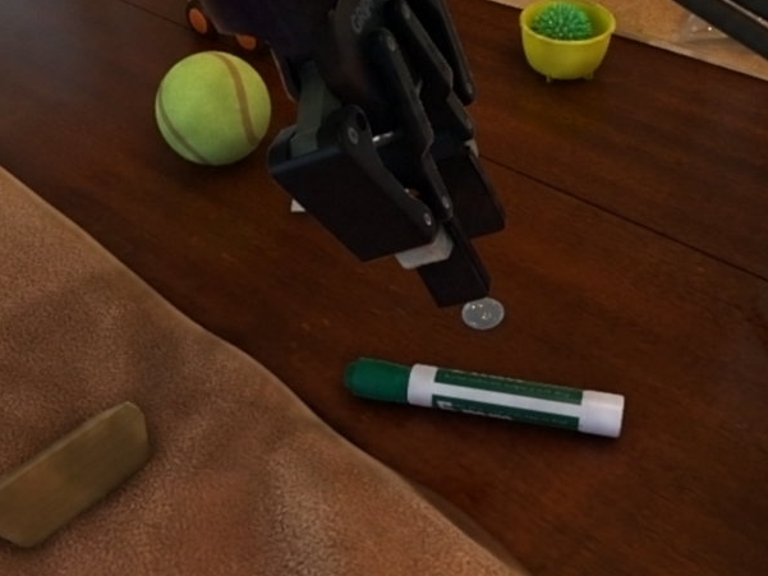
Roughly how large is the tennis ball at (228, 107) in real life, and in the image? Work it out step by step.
Real span ≈ 6.3 cm
Endpoints: (155, 107), (270, 107)
Span in pixels = 270 - 155 = 115 px
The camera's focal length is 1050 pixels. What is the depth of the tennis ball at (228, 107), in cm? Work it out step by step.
Distance from the camera = focal length · real span / span in pixels = 1050 · 6.3 / 115 = 57.5 cm
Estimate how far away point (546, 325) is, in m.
0.50
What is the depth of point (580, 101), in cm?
65.2
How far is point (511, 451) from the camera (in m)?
0.44
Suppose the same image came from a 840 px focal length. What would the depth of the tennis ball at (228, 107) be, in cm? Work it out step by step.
Distance from the camera = focal length · real span / span in pixels = 840 · 6.3 / 115 = 46.0 cm
